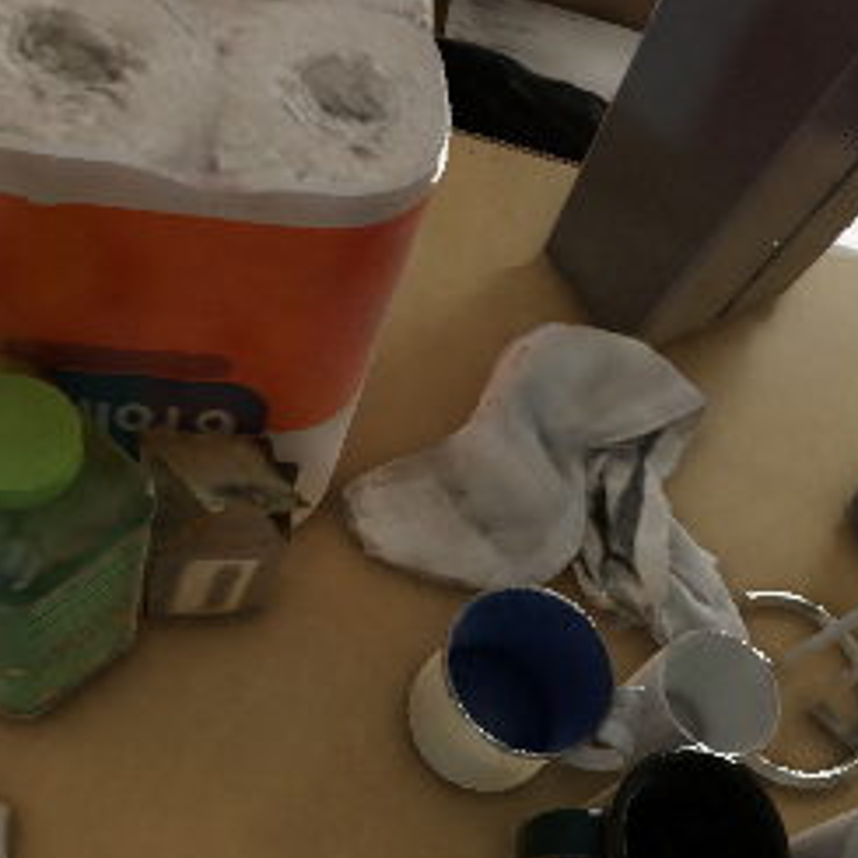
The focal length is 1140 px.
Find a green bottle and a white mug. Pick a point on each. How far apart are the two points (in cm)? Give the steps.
Green bottle: pixel (68, 590), depth ≈ 48.8 cm
White mug: pixel (499, 702), depth ≈ 67.8 cm
Difference across the image ≈ 20.8 cm
Depth difference = 67.8 - 48.8 = 19.0 cm
Distance = sqrt(difference across the image^2 + depth difference^2) = sqrt(20.8^2 + 19.0^2) = 28.2 cm
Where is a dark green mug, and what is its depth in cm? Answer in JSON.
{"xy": [691, 807], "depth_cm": 64.2}
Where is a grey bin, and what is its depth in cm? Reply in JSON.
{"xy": [810, 117], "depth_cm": 61.8}
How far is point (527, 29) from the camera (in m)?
1.420
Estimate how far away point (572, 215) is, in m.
0.813
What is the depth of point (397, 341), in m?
0.781
